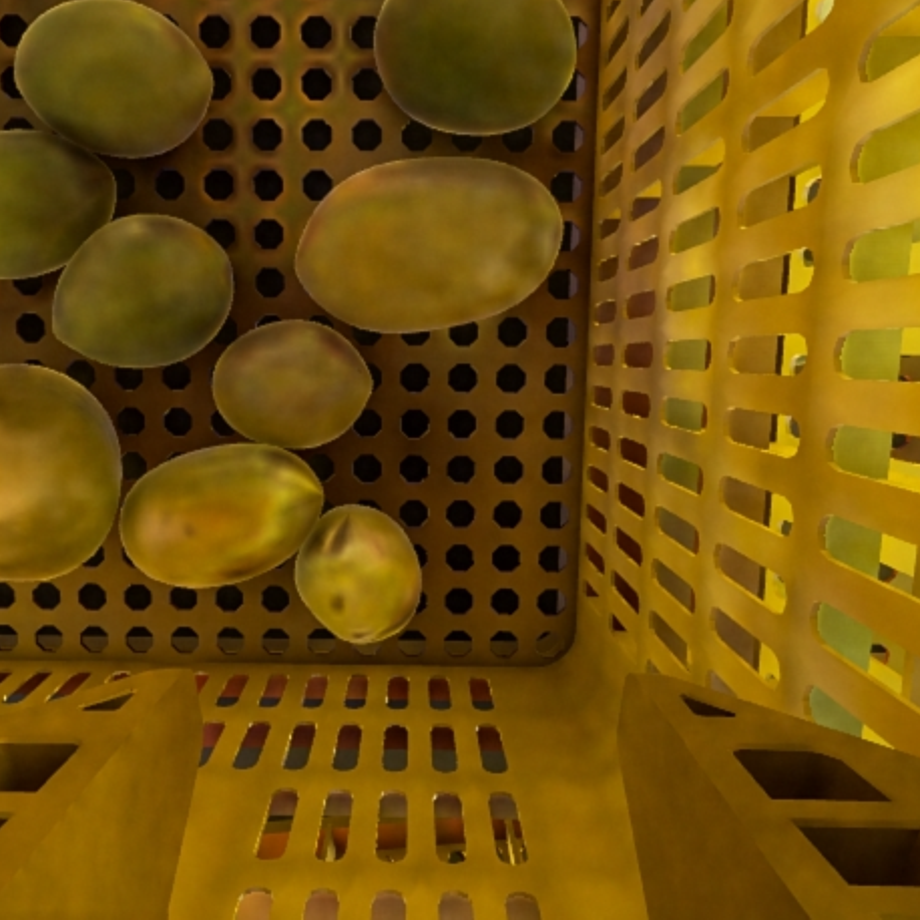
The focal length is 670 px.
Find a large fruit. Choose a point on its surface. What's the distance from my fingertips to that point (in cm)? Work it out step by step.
Where the fingertips would meet: pixel (408, 693), depth ≈ 9.3 cm
Large fruit: pixel (31, 511), depth ≈ 20.7 cm
Forward = object depth - fingertip depth = 20.7 - 9.3 = 11.4 cm
Right of the fingertips ≈ -11.6 cm
Down from the fingertips ≈ -1.3 cm
Distance = √(forward² + right² + down²) = √(11.4² + (-11.6)² + (-1.3)²) = 16.3 cm
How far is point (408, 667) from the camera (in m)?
0.284
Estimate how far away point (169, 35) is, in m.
0.222
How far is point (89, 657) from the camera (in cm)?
28.8
